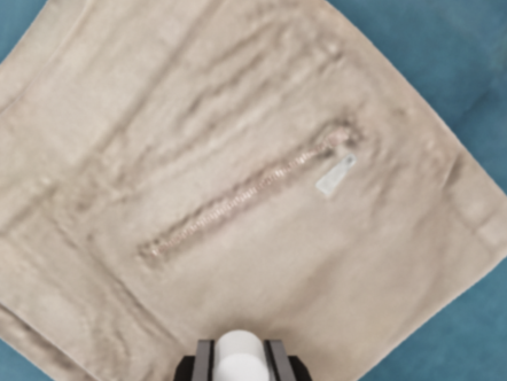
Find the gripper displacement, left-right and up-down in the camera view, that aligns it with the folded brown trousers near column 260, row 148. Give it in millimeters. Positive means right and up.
[11, 88]
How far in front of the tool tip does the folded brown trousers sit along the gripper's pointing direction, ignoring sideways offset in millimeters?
28
